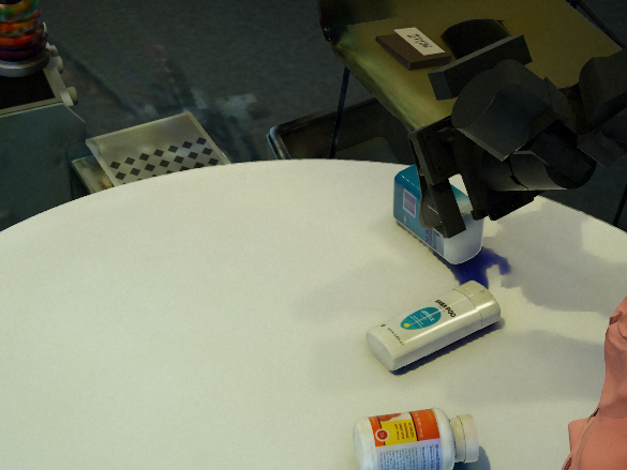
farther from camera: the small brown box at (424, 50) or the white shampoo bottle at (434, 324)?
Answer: small brown box
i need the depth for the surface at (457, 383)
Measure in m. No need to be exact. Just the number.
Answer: 1.5
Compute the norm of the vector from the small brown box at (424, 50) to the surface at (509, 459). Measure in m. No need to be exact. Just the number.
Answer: 1.2
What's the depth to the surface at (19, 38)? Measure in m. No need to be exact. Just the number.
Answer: 3.0
